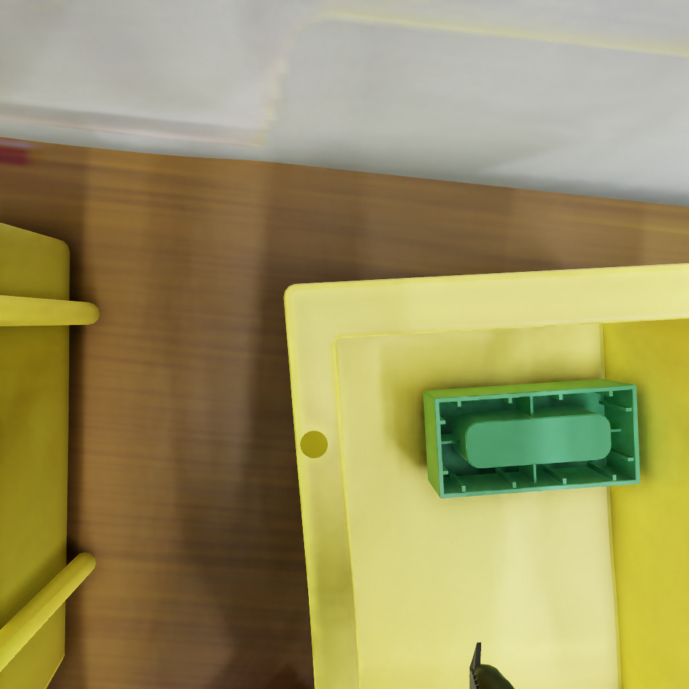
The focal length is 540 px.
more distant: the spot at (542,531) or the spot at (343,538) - the spot at (542,531)
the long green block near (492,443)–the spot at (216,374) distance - 9.5 cm
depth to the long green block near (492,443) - 16.6 cm
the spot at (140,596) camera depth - 19.0 cm
